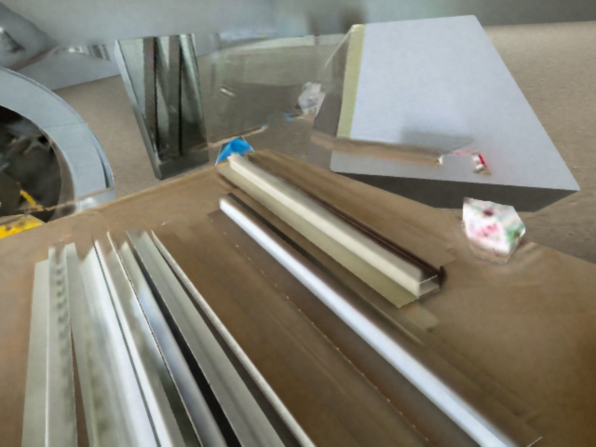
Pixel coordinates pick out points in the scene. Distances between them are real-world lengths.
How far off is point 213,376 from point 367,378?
0.110m

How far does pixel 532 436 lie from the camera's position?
270 mm

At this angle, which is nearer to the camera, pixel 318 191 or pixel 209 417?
pixel 209 417

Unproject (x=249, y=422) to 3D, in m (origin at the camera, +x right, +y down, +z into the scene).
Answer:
(-0.030, 0.124, 0.306)

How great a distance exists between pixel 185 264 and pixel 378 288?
0.656 feet

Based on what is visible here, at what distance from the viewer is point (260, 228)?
1.854 ft

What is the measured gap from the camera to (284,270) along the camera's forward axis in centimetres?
50.7

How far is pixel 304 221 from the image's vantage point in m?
0.606

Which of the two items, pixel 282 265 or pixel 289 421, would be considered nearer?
pixel 289 421

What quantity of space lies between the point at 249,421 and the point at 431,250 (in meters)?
0.234

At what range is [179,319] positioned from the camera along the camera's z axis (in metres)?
0.420

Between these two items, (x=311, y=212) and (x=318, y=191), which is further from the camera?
(x=318, y=191)

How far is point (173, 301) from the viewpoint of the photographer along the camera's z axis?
44.9cm

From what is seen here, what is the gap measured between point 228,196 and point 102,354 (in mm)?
316

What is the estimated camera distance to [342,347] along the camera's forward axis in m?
0.386

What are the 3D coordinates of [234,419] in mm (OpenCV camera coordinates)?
(-40, 124, 310)

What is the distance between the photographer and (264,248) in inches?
21.96
